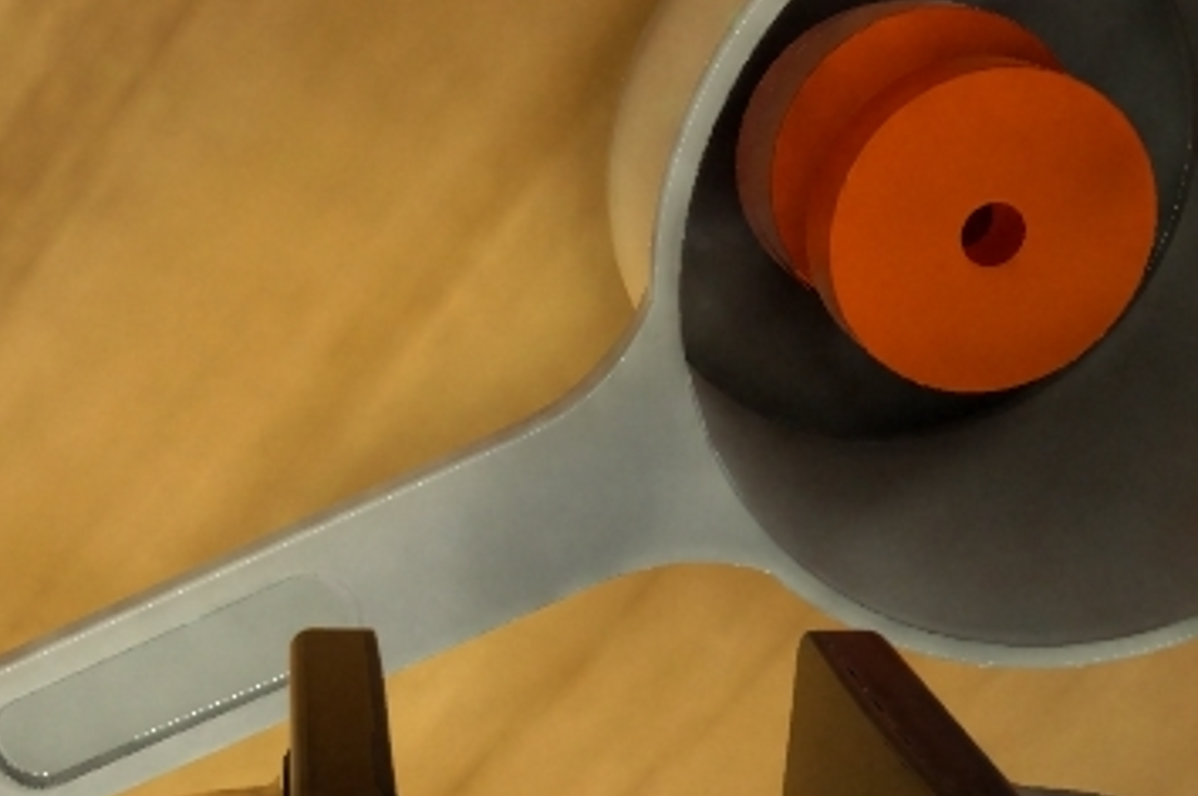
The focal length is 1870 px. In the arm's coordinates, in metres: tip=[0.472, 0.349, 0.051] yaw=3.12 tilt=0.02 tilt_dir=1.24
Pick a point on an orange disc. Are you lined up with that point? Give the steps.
Orange disc: pixel (1037, 241)
Spot straight below the gripper: (479, 437)
Gap right in the picture ~ 0.057 m
Gap up in the picture ~ 0.033 m
Picture right, in the arm's axes = (cos(yaw), sin(yaw)) = (cos(3.12), sin(3.12)) = (-1.000, 0.022)
Picture up, in the arm's axes = (-sin(yaw), cos(yaw)) = (-0.022, -1.000)
Move = gap right * picture right + gap up * picture up = 0.057 * (-1.000, 0.022) + 0.033 * (-0.022, -1.000) = (-0.058, -0.032) m
New position = tip + move = (0.472, 0.349) + (-0.058, -0.032) = (0.414, 0.317) m
Distance to move = sqrt((-0.058)**2 + (-0.032)**2) = 0.066 m
Lined up (within 0.02 m)? 0.066 >= 0.02, so no
